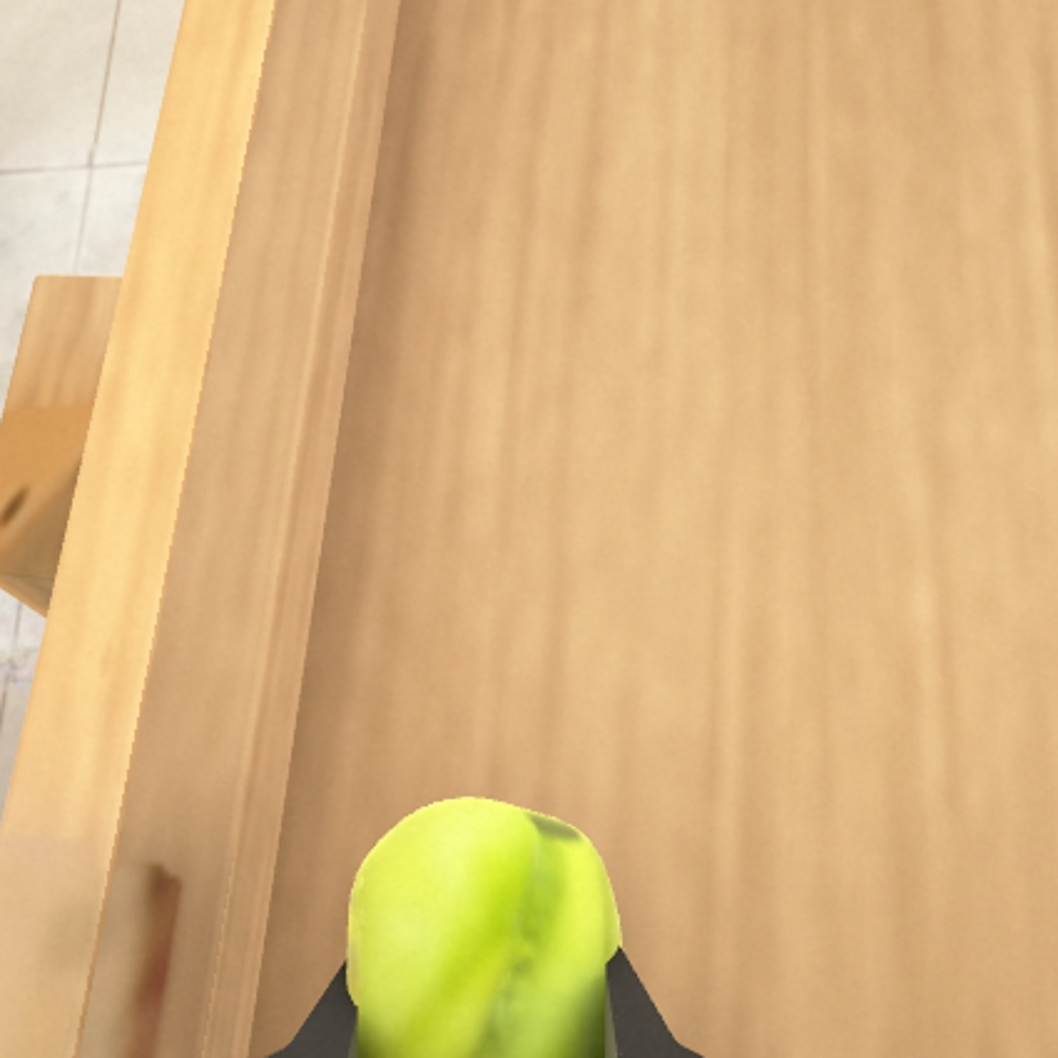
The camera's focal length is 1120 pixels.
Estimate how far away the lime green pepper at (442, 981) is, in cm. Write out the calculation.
True size ≈ 3.4 cm
Edge pixels: (346, 970), (604, 1001)
Size in the image = √((604 − 346)² + (1001 − 970)²) = 260 px
Depth = focal length × true size / size in the image = 1120 × 3.4 / 260 = 14.6 cm
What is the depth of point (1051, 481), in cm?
23.5
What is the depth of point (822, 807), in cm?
21.9
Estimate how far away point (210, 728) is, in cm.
19.4
